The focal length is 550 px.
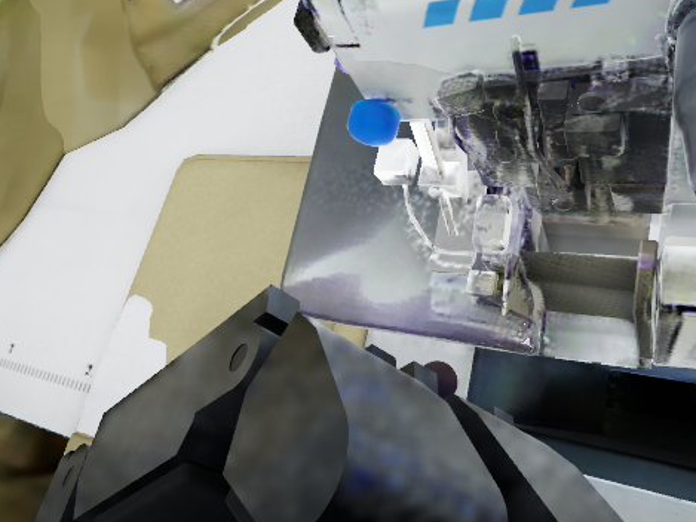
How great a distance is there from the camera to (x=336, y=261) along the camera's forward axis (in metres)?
0.243

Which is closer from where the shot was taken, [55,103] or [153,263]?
[153,263]

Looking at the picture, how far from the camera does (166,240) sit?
16.49 inches

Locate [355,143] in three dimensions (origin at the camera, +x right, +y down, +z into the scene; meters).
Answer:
(0.003, -0.056, 0.261)

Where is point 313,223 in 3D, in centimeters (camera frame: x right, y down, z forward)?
(-1.6, -1.8, 25.5)

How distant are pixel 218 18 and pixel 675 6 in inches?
18.16

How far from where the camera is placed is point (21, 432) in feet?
2.516

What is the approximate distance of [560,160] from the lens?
0.181 metres

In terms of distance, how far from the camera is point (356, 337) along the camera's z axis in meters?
0.330

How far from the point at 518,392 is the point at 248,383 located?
0.262 metres

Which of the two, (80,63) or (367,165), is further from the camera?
(80,63)

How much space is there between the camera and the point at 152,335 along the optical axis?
1.275ft

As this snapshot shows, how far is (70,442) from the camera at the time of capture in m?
0.388

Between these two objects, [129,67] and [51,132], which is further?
[51,132]

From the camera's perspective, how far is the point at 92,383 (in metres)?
0.397

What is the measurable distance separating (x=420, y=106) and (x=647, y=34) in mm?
64

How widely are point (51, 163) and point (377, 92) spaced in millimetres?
468
